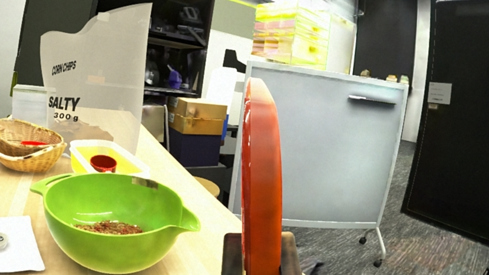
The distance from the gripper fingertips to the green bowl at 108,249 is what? 9 in
